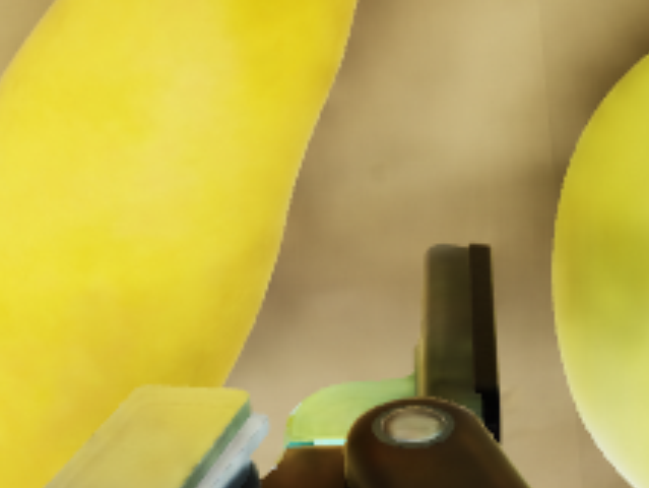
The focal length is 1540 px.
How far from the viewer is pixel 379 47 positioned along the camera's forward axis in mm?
171

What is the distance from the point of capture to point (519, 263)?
0.20m

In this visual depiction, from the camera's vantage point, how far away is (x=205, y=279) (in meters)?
0.15

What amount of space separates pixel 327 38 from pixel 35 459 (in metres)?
0.05

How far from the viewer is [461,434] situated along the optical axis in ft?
0.40

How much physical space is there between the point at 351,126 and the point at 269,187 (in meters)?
0.03

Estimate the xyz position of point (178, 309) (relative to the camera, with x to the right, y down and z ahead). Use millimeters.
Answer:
(-14, 7, 154)

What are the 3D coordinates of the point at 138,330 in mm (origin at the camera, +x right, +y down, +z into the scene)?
(-18, 9, 154)

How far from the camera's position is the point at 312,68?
0.14 metres

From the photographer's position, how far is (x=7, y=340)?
153 mm

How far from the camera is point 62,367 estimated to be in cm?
15.4

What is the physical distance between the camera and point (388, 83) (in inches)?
6.87

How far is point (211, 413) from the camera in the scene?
0.12 meters

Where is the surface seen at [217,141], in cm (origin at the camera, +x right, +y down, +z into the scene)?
(-1.0, -0.9, 14.3)
